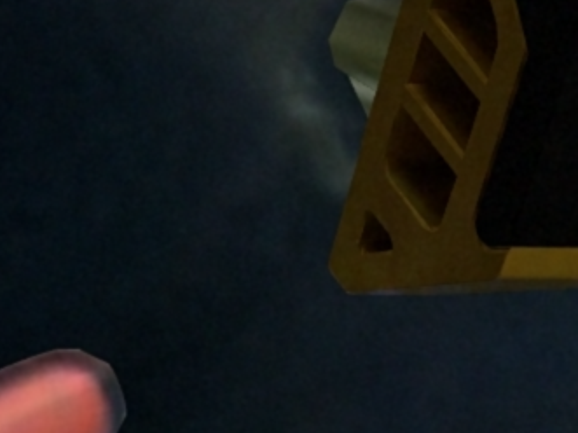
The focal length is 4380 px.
Q1. Any idea how far pixel <498, 245> is from pixel <365, 184> in inches? A rough figure will do.
A1. 1

Q2. Any idea how far pixel <393, 292> is from pixel <86, 365> in inches? A rough figure will do.
A2. 7

Q3. Compute the depth of pixel <498, 245> in camera coordinates. Answer in inches. A rough figure will do.
A3. 17

Q4. Estimate depth: pixel <393, 292>. Answer in inches. A rough figure will do.
A4. 18

Q5. distance camera pixel <433, 245>
Answer in inches. A rough figure will do.
A5. 18

